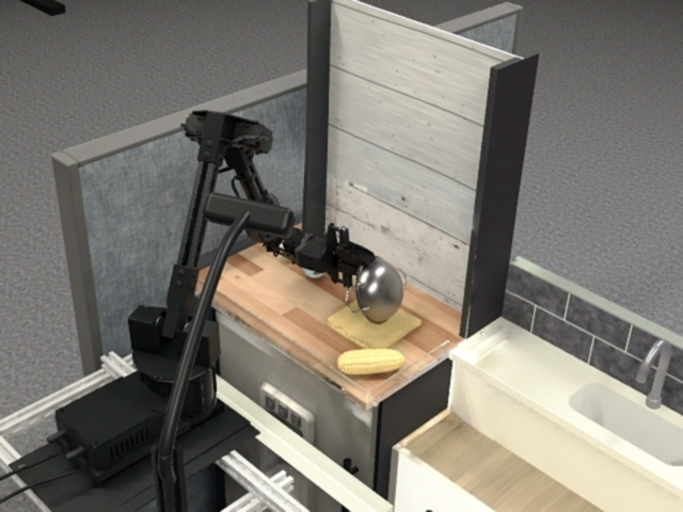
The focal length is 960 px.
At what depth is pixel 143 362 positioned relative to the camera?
116.5cm

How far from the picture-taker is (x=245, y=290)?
4.836 ft

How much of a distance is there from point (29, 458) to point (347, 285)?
0.497m

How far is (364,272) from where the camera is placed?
4.429ft

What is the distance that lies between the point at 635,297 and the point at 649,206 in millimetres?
521

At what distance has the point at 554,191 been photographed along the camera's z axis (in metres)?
3.029

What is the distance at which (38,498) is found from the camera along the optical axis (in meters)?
1.107

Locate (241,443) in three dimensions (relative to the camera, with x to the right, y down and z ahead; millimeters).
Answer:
(-123, 231, 1187)

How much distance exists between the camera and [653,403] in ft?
4.149

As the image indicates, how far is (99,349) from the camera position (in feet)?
4.856

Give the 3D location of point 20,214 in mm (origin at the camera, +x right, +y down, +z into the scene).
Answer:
(-936, -120, 2813)

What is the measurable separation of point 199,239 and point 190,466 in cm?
27.2

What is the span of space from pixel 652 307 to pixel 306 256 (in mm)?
1434

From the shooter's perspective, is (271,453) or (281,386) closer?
(281,386)

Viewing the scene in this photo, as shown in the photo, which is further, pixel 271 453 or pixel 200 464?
pixel 271 453

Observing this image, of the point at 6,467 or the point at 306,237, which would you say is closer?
the point at 6,467

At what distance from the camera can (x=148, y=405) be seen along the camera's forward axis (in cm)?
114.9
